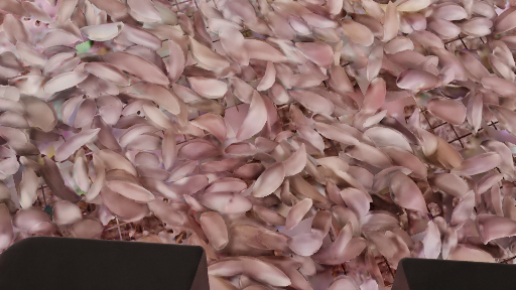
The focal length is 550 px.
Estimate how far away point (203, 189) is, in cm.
30.6
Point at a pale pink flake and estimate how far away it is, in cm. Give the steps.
Location: (105, 74)
Endpoints: (88, 62), (128, 82)
Size in pixels = sqrt((128 - 88)^2 + (82 - 62)^2) = 45 px
Physical size ≈ 2.6 cm
Depth = focal length * physical size / size in pixels = 550 * 2.6 / 45 = 31.8 cm
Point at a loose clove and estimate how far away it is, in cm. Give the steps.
Location: (495, 224)
Endpoints: (492, 214), (499, 237)
Size in pixels = sqrt((499 - 492)^2 + (237 - 214)^2) = 24 px
Physical size ≈ 1.2 cm
Depth = focal length * physical size / size in pixels = 550 * 1.2 / 24 = 27.5 cm
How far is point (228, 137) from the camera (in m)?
0.324
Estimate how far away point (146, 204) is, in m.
0.295
